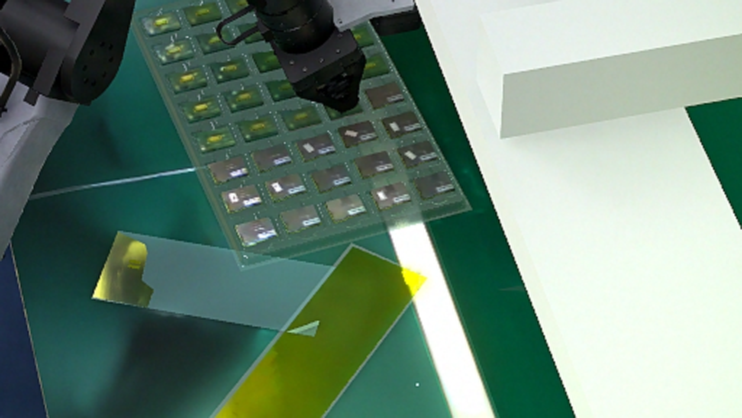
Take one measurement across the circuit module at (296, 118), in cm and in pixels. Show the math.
Actual size ≈ 3.0 cm
Edge pixels: (284, 122), (317, 114)
Size in the image = sqrt((317 - 284)^2 + (122 - 114)^2) = 34 px
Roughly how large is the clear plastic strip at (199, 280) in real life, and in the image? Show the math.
Actual size ≈ 17.7 cm
Edge pixels: (104, 264), (310, 299)
Size in the image = sqrt((310 - 104)^2 + (299 - 264)^2) = 209 px
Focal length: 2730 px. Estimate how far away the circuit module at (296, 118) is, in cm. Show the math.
Depth = focal length * actual size / size in the image = 2730 * 3.0 / 34 = 240.9 cm
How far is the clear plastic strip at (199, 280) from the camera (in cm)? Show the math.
Depth = focal length * actual size / size in the image = 2730 * 17.7 / 209 = 231.2 cm
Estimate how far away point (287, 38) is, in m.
2.305
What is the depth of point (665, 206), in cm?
89.8
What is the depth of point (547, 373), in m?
2.224
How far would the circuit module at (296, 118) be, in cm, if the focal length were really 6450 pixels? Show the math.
Depth = focal length * actual size / size in the image = 6450 * 3.0 / 34 = 569.1 cm
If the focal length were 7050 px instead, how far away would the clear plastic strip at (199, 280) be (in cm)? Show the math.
Depth = focal length * actual size / size in the image = 7050 * 17.7 / 209 = 597.1 cm
